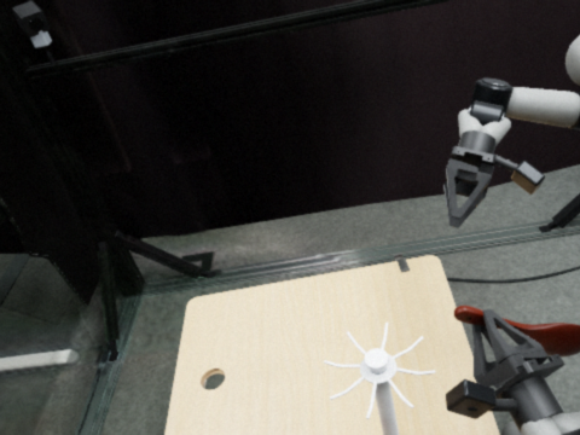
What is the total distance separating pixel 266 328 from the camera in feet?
4.073

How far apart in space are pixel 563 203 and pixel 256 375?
1648mm

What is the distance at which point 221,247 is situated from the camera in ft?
8.271

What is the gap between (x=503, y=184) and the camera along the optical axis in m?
2.433

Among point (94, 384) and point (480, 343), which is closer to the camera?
point (480, 343)

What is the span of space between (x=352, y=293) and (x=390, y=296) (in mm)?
87

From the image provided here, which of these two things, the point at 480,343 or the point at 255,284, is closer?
the point at 480,343

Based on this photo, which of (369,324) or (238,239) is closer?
(369,324)

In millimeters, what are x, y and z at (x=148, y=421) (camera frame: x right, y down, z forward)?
(-461, 662, 1883)

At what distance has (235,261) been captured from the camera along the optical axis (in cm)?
242.3

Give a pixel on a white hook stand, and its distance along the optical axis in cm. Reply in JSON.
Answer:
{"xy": [381, 371], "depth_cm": 59.1}

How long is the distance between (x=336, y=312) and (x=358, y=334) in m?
0.080

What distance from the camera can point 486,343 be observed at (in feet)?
5.967

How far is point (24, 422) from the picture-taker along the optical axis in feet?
6.550

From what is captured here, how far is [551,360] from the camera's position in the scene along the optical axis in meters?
0.666

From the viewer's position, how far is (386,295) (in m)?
1.238

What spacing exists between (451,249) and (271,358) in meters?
1.202

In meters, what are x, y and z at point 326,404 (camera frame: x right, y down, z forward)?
(0.069, 0.346, 1.058)
